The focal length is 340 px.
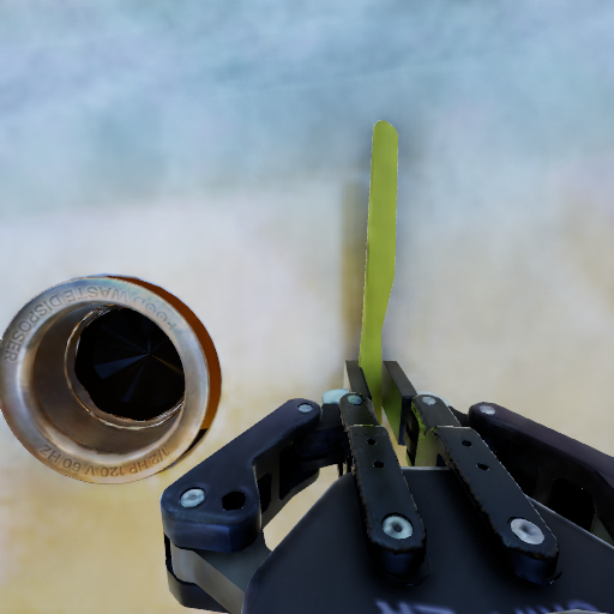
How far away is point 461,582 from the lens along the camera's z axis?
0.064m

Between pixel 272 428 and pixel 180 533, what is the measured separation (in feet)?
0.123

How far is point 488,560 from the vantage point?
6.8 centimetres

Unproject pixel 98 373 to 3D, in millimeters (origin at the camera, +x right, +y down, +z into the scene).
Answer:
(-143, 46, 234)

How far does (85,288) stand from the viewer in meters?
0.177

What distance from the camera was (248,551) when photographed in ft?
0.248

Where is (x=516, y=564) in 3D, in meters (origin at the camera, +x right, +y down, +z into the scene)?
(0.039, 0.048, 0.064)

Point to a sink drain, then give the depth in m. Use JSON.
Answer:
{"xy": [90, 366], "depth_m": 0.228}

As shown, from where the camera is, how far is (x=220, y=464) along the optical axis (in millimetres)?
89

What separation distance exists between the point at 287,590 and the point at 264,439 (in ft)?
0.135

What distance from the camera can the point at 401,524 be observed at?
2.66 inches

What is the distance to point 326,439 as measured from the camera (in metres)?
0.116

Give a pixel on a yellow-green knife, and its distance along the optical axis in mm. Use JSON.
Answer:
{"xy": [387, 185], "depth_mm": 143}

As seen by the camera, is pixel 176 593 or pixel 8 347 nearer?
pixel 176 593

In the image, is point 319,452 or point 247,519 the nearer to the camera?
point 247,519

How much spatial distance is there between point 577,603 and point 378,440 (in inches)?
1.84

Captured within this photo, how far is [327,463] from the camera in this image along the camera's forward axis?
119 millimetres
